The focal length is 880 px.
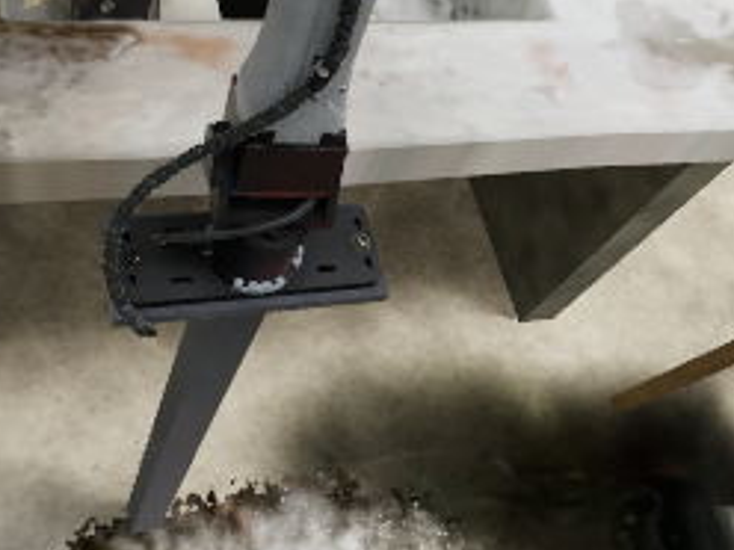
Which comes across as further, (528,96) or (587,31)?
(587,31)

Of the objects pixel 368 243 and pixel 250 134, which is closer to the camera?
pixel 250 134

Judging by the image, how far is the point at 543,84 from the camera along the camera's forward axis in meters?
0.863

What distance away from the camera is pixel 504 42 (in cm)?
87.5

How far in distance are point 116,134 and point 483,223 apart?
1.258 metres

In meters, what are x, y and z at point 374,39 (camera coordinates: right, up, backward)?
(0.007, 0.223, -0.822)

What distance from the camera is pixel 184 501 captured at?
1.433 m

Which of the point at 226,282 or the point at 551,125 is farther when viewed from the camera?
the point at 551,125

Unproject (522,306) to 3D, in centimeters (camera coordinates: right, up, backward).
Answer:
(30.5, -5.9, -175.4)

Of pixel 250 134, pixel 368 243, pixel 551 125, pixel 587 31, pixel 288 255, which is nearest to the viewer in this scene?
pixel 250 134

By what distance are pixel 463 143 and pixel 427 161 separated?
0.120 feet

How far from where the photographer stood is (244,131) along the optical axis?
504mm

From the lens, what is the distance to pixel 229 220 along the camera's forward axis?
576 mm

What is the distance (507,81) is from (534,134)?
2.50 inches

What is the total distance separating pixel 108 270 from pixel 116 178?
17.5 cm

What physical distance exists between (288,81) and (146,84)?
10.65 inches

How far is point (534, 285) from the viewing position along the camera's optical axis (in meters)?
1.708

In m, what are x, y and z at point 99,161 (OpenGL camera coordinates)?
(-0.210, 0.090, -0.677)

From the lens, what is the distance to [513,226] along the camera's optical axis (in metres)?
1.758

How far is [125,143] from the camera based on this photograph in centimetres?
68.6

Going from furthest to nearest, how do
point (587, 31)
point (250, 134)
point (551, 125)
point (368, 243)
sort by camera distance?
point (587, 31) > point (551, 125) > point (368, 243) > point (250, 134)

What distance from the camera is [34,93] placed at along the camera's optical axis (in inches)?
26.82

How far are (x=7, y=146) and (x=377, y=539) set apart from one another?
40.93 inches
